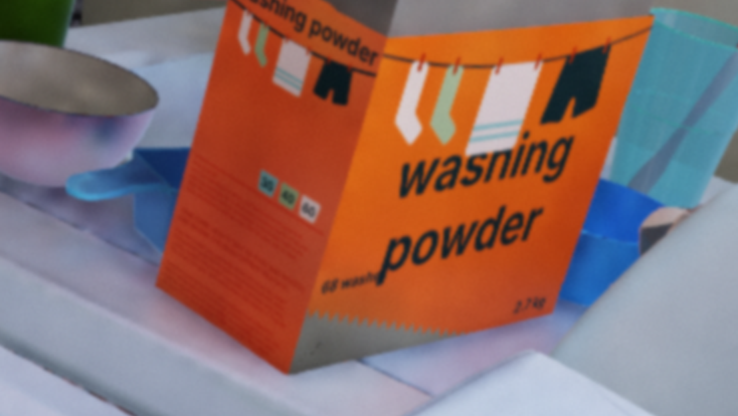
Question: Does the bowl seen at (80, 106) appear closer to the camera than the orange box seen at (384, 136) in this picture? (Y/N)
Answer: N

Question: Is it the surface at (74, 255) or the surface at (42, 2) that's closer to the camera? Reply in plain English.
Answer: The surface at (74, 255) is nearer the lens.

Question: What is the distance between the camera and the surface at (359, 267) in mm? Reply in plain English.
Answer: I'd say 883 millimeters.

